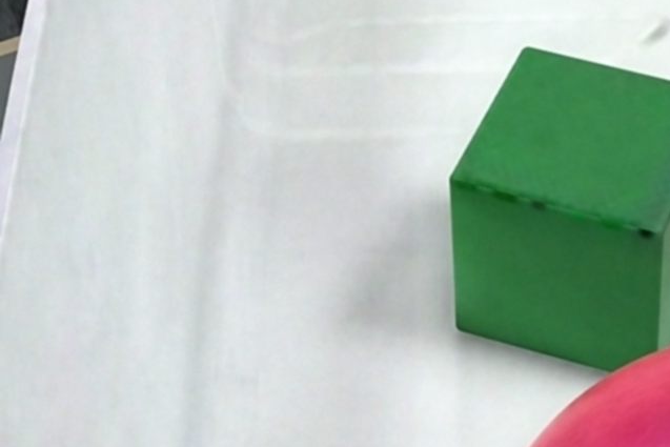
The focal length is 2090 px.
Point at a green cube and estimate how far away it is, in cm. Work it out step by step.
Location: (570, 250)
Edge pixels: (548, 355), (616, 67)
Size in the image = sqrt((616 - 548)^2 + (355 - 67)^2) = 296 px
True size ≈ 5.4 cm
Distance from the camera = focal length * true size / size in the image = 2090 * 5.4 / 296 = 38.1 cm
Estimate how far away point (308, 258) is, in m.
0.406
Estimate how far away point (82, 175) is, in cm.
32.4
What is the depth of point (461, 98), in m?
0.436
